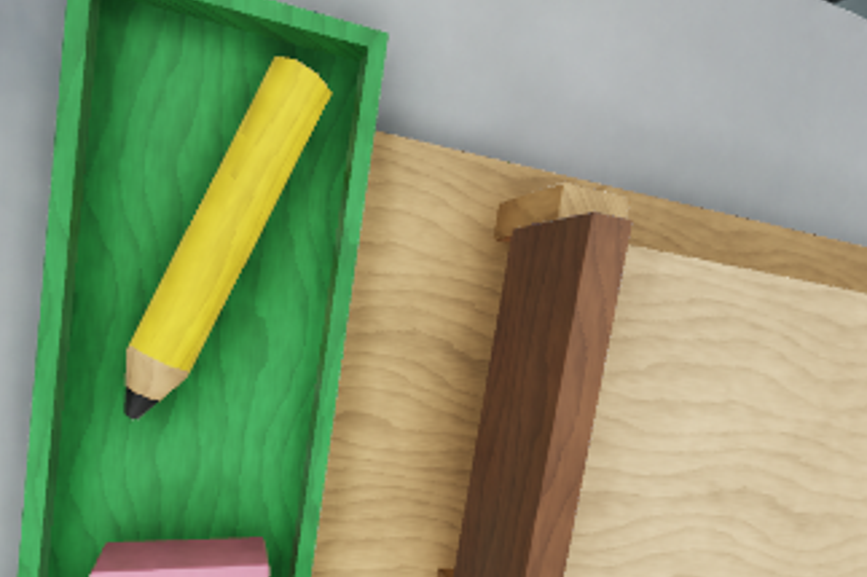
### Quick one: depth of the pencil at <159, 344>?
Around 11.3 centimetres.

### how long is the thing, the pencil at <159, 344>
Around 8.0 centimetres.

### From this photo, how wide is the pencil at <159, 344>?
Around 1.3 centimetres.

